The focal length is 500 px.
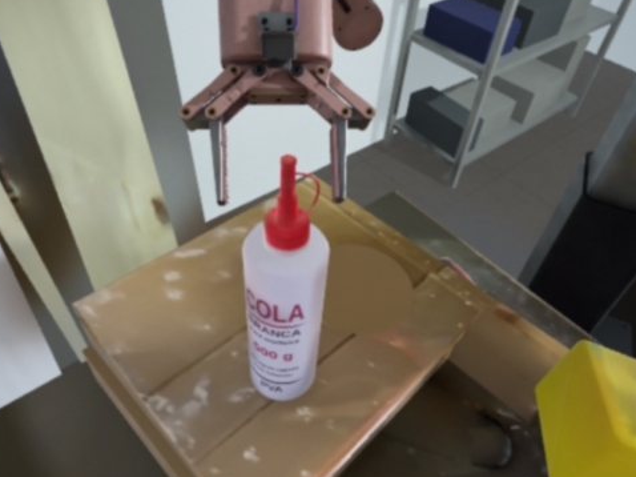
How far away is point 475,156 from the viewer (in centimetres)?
217.5

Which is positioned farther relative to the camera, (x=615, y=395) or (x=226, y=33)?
(x=226, y=33)

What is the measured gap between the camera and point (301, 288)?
338 mm

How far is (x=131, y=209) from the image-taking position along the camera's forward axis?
1.118m

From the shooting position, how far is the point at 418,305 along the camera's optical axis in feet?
1.757

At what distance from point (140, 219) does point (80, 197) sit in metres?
0.147

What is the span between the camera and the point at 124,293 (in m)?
0.523

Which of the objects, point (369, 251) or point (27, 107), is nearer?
point (369, 251)

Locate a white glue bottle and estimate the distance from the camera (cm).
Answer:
[270,284], 33.3 cm

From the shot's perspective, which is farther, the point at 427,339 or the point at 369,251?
the point at 369,251

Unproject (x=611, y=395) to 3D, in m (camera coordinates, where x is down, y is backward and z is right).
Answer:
(0.057, -0.181, 0.107)

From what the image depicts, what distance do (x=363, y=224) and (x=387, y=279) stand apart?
89 millimetres

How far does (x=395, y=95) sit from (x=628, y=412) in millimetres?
2147

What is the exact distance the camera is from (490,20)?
1.845 metres

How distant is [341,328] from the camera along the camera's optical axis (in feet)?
1.669

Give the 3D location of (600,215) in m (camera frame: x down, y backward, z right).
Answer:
(-0.035, -0.763, 0.433)

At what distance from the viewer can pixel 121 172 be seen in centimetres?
106.1

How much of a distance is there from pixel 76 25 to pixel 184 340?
0.675 meters
